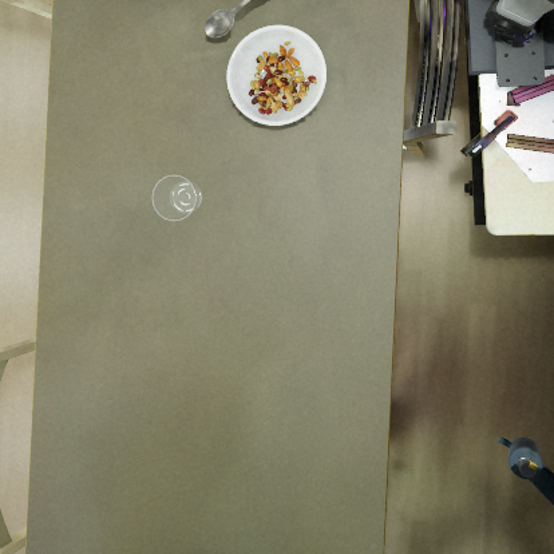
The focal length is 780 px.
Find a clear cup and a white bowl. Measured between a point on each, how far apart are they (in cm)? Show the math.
Clear cup: at (179, 194), depth: about 136.9 cm
White bowl: at (245, 70), depth: about 132.8 cm
Gap in the image plane: about 24.2 cm
Depth gap = 136.9 - 132.8 = 4.1 cm
Total distance = sqrt(gap in the image plane^2 + depth gap^2) = sqrt(24.2^2 + 4.1^2) = 24.5 cm
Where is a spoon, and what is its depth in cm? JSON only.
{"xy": [222, 23], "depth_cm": 128.0}
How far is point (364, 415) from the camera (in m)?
1.29
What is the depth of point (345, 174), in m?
1.31
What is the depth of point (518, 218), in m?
1.30
